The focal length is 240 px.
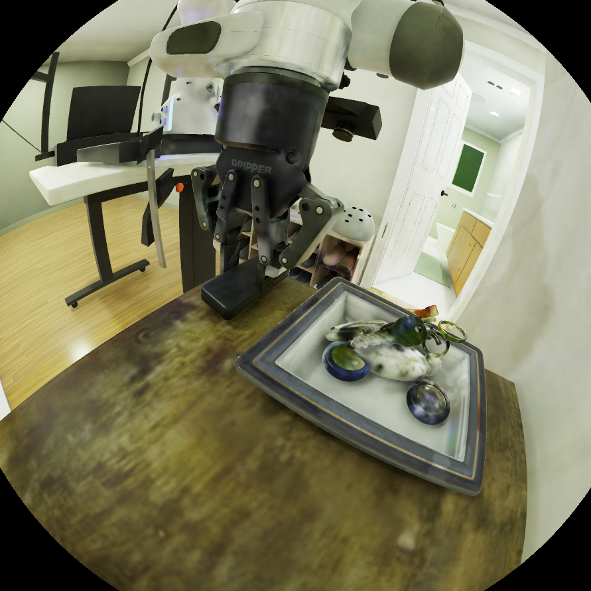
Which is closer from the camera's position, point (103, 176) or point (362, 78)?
point (103, 176)

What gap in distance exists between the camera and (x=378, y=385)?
155mm

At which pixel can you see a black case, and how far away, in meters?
(228, 292), 0.189 meters

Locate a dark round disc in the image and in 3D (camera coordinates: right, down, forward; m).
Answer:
(430, 410), at (0.090, 0.078, 0.130)

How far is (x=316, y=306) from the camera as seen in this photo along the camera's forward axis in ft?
0.605

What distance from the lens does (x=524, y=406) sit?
0.142m

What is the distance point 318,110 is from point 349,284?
0.500 feet

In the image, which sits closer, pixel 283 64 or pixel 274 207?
pixel 283 64

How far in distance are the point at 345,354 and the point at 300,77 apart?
0.186 m

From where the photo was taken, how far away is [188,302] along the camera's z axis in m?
0.198

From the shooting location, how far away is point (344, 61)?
0.334 ft

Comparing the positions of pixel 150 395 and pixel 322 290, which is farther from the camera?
pixel 322 290

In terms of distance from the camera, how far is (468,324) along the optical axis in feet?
1.278

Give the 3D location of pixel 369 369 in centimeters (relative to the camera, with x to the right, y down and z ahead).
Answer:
(5.2, 5.2, 15.7)

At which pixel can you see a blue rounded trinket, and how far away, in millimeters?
(355, 371), 152 millimeters

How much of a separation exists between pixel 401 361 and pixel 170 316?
0.603 feet

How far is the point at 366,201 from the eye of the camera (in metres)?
1.547

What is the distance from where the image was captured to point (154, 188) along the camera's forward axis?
318 mm

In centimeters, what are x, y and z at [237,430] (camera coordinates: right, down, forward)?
(-3.3, 7.6, 11.7)

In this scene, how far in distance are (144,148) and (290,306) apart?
343 mm
